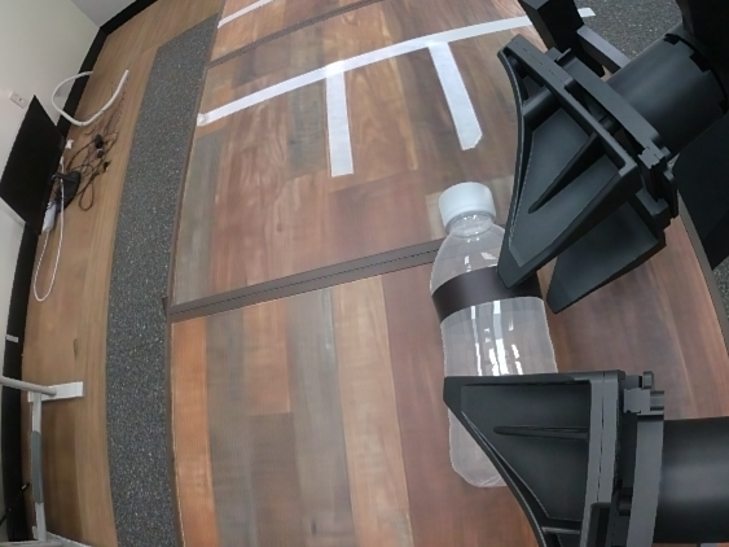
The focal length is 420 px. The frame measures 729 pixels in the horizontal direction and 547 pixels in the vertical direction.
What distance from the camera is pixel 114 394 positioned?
138.9cm

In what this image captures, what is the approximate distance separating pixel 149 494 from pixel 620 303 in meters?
1.499

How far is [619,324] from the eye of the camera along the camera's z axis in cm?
32.0

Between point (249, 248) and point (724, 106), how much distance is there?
463 mm

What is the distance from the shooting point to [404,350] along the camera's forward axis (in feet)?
1.240

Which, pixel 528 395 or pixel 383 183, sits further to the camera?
pixel 383 183

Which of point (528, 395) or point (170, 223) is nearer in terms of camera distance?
point (528, 395)

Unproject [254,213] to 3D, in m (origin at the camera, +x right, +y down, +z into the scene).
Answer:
(-0.132, -0.073, 0.494)

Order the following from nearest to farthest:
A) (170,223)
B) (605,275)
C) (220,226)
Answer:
(605,275)
(220,226)
(170,223)

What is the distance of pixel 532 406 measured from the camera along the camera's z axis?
0.524 feet

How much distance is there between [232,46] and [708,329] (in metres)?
0.805

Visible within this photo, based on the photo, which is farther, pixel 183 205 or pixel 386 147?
pixel 183 205

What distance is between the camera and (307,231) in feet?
1.504

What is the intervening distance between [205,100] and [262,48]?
128 millimetres

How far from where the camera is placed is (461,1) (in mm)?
519

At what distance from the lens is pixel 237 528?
0.367 metres

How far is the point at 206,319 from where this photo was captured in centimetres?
46.5

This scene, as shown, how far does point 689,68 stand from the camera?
149 mm

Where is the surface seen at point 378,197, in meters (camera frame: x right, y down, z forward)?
(0.015, -0.080, 0.443)

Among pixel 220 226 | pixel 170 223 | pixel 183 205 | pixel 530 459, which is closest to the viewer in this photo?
pixel 530 459

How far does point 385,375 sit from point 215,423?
196mm

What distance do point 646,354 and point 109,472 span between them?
1.706 metres

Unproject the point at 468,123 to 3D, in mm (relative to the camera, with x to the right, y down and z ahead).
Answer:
(114, -166, 440)
